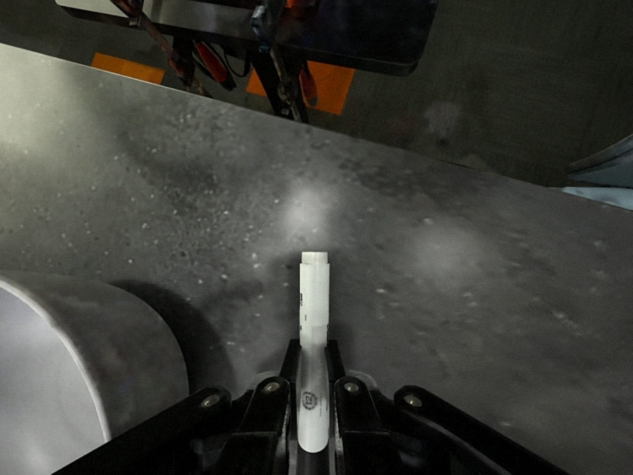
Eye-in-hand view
| closest to lens, point (570, 316) or point (271, 77) | Point (570, 316) |
| depth at point (509, 22) | 42 inches |
| farther from viewpoint point (384, 89) vs point (360, 184) | Point (384, 89) |
